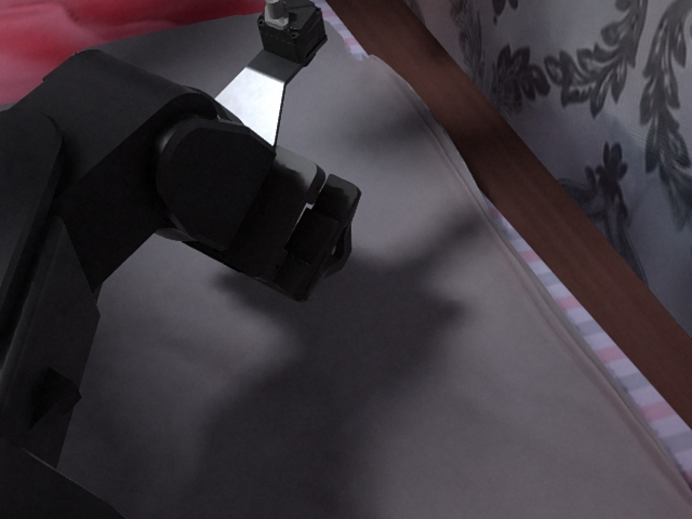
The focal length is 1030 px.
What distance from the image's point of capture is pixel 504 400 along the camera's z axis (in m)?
0.579

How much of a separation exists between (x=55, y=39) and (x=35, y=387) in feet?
1.873

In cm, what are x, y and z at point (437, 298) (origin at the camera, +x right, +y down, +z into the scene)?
(5.6, 2.4, 63.7)

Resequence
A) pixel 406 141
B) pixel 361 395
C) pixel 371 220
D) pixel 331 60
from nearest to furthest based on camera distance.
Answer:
1. pixel 361 395
2. pixel 371 220
3. pixel 406 141
4. pixel 331 60

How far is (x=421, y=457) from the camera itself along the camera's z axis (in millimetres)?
550

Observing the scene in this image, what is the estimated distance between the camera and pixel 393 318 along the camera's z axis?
24.59 inches

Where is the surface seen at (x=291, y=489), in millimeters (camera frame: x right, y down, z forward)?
(-28, 119, 535)

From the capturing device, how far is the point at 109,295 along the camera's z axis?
632 mm

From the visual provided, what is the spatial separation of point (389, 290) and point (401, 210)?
0.250ft

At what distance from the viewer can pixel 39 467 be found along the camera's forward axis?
308 mm

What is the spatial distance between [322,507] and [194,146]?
0.204 metres

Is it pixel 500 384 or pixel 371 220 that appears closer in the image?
pixel 500 384

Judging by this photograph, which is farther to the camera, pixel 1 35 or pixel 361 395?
pixel 1 35

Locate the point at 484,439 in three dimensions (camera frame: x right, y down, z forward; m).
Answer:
(0.076, 0.098, 0.560)

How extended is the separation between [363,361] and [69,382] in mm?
256

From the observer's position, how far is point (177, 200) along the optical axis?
0.444m

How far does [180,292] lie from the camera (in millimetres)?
635

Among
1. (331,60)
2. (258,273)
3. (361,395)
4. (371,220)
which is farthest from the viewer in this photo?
(331,60)

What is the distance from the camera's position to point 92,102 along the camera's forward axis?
0.428 meters

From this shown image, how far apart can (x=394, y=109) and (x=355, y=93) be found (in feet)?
0.121

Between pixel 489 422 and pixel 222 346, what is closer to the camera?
pixel 489 422

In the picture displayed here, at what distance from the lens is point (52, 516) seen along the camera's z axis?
30.7cm

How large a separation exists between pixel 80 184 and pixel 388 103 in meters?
0.416
